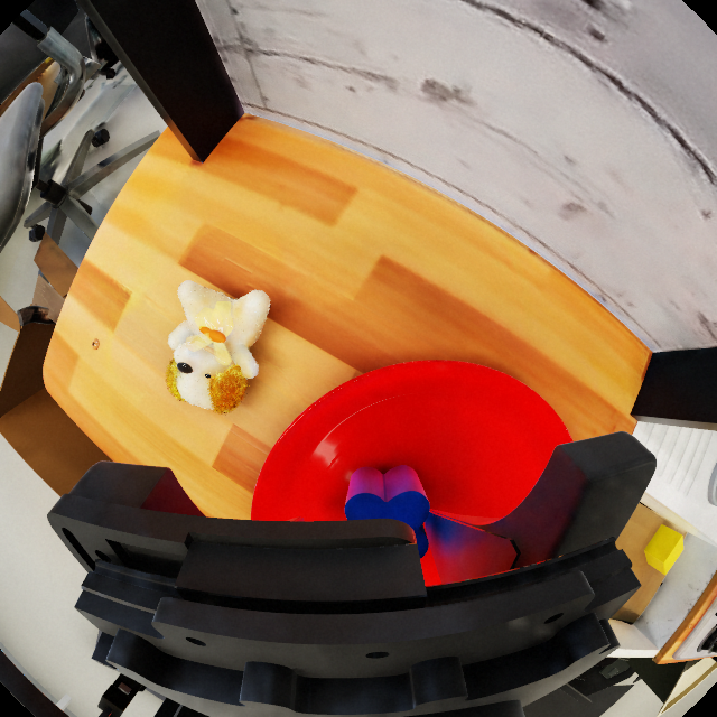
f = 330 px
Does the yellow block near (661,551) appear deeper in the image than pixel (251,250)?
yes
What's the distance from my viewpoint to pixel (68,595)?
about 0.744 meters
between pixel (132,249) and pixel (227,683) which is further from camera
pixel (132,249)
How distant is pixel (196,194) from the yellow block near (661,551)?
about 0.564 meters
